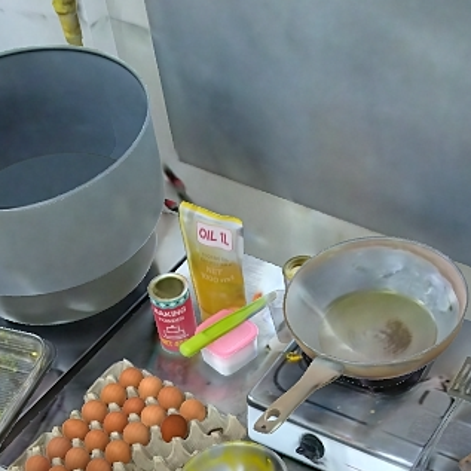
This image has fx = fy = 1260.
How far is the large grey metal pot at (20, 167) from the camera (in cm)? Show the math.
Physical span ≈ 54.7 cm
Edge pixels: (4, 50), (51, 325)
Span in pixels = sqrt((51 - 4)^2 + (325 - 50)^2) = 279 px
Distance from the camera = focal length * physical span / span in pixels = 1260 * 54.7 / 279 = 247.0 cm
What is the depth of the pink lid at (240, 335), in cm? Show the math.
Physical span ≈ 9.9 cm
Edge pixels: (212, 354), (256, 326)
Span in pixels = sqrt((256 - 212)^2 + (354 - 326)^2) = 52 px
Distance from the camera = focal length * physical span / span in pixels = 1260 * 9.9 / 52 = 239.9 cm
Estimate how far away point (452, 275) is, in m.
2.113
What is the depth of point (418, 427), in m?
2.023
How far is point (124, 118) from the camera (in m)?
2.465
